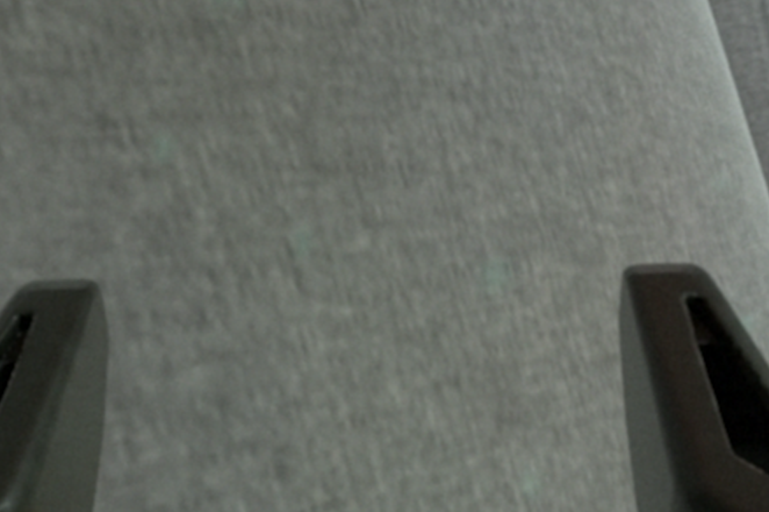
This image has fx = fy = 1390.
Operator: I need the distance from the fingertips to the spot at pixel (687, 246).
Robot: 22.8 cm
